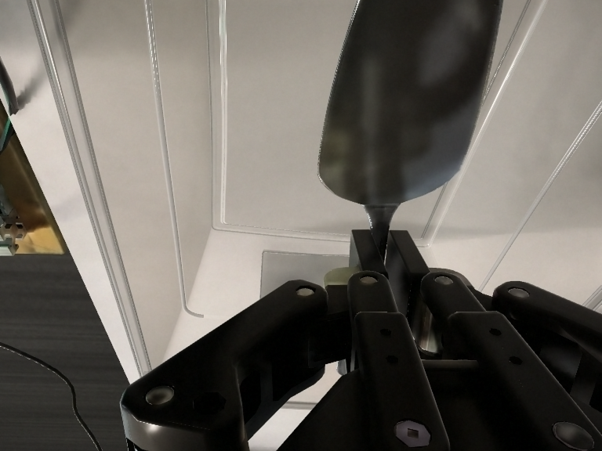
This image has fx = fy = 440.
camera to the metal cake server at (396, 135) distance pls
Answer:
5.1 in.
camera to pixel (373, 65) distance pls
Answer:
4.4 in.
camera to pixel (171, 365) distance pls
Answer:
3.6 in.
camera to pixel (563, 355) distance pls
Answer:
4.6 in.
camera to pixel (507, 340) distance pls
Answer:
3.7 in.
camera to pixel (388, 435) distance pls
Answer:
2.7 in.
